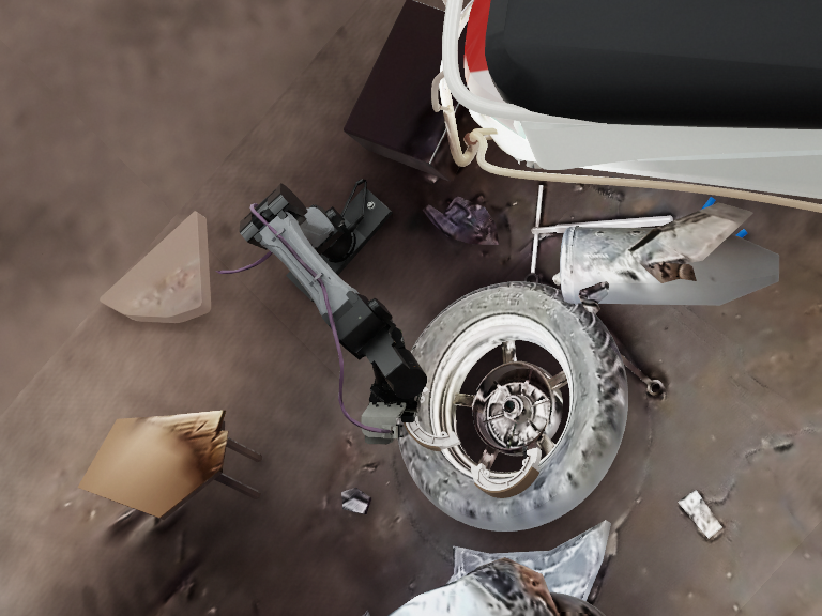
[request] Could you tell me the width of the brown cardboard sheet located at (160, 468) (centimetres)?
[reply] 17 cm.
[request] How far are the brown cardboard sheet located at (160, 468) and the dark rag located at (462, 227) from each other (centimetres)?
[reply] 66 cm.
[request] Compute the depth of the off-white brake shoe located at (452, 441) in camera coordinates. Give it in centimetres.
[reply] 418 cm.
[request] From this vantage point, how far off is the small metal scrap located at (361, 503) (centimetres)?
[reply] 434 cm.
